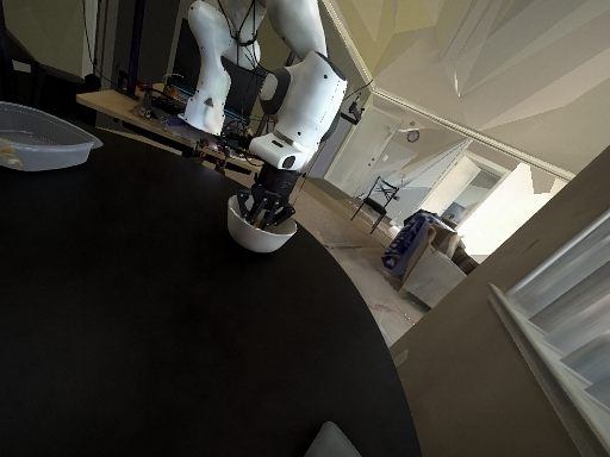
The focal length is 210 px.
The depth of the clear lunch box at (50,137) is 439 millimeters.
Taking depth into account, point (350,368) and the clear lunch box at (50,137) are 734 millimeters apart.
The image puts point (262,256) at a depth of 479 millimeters.
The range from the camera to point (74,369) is 199 millimeters.
